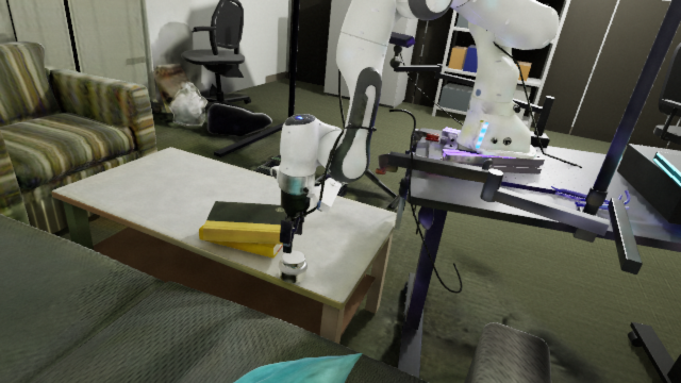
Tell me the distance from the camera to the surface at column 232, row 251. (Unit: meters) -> 1.20
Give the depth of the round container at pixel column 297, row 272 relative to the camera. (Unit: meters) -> 1.08
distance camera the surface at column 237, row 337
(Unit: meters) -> 0.93
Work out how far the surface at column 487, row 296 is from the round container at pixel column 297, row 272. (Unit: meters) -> 1.12
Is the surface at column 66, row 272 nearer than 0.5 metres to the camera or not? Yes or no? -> No
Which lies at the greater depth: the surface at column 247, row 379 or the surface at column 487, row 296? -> surface at column 487, row 296
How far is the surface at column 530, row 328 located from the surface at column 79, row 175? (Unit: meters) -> 2.10
